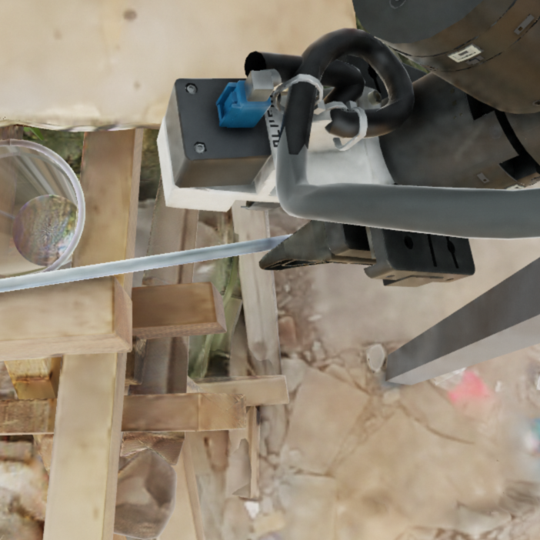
Question: I'd like the distance from the camera to the steel rod at <86, 275>.
Answer: 368 millimetres.

Question: Does pixel <233, 275> appear deeper in the image than pixel <502, 175>?
Answer: Yep.

Question: Pixel <231, 85>: more than 400 millimetres from the lens or not?
Answer: Nope.

Question: i need the depth for pixel <435, 194>
Answer: 143 millimetres.

Question: how about pixel <186, 88>, is it farther than 600 millimetres from the camera
Answer: Nope.

Question: For this image, determine the depth of pixel <384, 280>.
Answer: 289 millimetres.

Question: the depth at pixel <499, 209>?
Answer: 137 millimetres.

